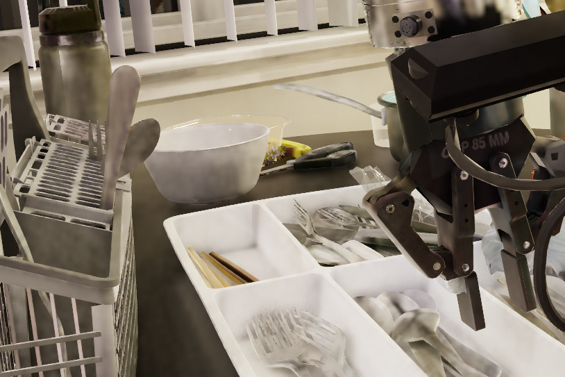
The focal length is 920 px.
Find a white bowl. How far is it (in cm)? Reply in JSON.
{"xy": [221, 150], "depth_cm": 106.5}
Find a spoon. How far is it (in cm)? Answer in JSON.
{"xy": [409, 331], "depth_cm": 66.1}
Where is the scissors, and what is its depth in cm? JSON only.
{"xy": [327, 154], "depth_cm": 128.8}
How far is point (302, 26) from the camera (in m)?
1.694
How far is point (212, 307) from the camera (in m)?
0.671
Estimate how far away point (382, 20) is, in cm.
50.0
